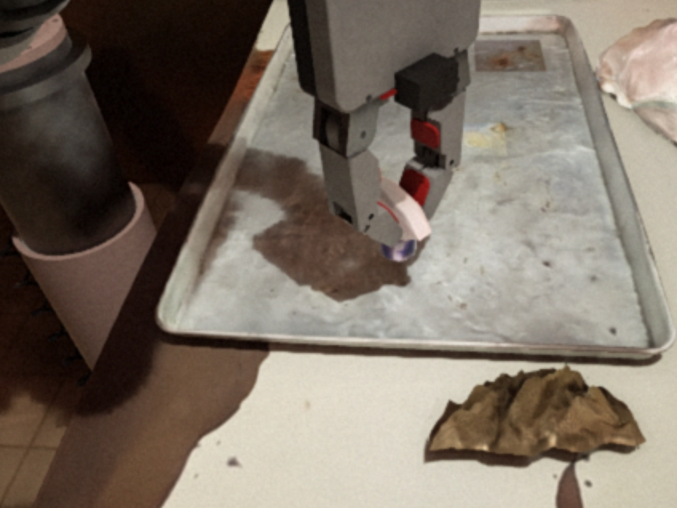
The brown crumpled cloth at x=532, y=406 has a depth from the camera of four hundred fifty-six millimetres.
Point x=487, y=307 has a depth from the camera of five hundred seventy-three millimetres.
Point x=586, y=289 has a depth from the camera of five hundred seventy-eight millimetres.
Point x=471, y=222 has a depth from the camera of six hundred fifty-eight millimetres.
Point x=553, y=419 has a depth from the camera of four hundred fifty-three millimetres.
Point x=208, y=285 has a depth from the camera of six hundred twenty-six millimetres.
